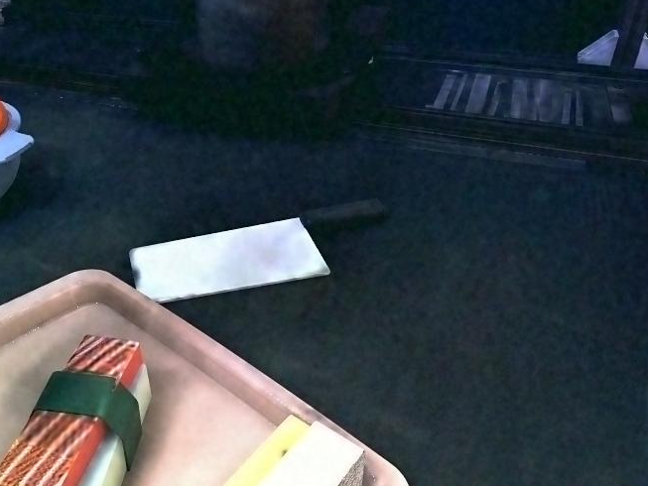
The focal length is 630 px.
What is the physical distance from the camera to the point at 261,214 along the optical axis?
41.5 centimetres

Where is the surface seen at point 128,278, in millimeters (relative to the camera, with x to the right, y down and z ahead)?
(-114, 21, 355)

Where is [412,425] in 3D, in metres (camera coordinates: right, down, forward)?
(0.038, 0.080, 0.280)

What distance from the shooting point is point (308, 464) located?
0.218m

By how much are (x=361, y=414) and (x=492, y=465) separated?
0.187ft

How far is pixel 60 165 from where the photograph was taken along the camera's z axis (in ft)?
1.522

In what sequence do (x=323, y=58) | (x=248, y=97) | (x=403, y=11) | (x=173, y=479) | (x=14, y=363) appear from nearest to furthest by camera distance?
(x=173, y=479), (x=14, y=363), (x=248, y=97), (x=323, y=58), (x=403, y=11)

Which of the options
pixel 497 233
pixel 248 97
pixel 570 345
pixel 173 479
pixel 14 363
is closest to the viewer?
pixel 173 479

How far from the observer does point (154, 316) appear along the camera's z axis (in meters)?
0.311

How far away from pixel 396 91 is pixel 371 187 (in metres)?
0.187

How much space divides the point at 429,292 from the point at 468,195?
4.46 inches

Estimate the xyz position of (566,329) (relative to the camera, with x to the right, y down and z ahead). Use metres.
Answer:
(0.123, 0.044, 0.335)

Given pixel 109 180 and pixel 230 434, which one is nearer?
pixel 230 434

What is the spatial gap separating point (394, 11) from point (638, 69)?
0.854 ft

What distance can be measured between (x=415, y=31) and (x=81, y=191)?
1.460 ft

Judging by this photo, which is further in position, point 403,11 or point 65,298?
point 403,11

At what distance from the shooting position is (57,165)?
18.26 inches

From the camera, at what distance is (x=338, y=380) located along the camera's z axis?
0.300 meters

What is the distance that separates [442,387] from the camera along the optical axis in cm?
29.9

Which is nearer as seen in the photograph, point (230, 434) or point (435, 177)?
point (230, 434)

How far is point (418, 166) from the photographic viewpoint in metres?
0.476

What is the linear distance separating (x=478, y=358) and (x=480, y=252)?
9.1cm

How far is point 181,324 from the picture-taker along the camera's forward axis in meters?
0.306
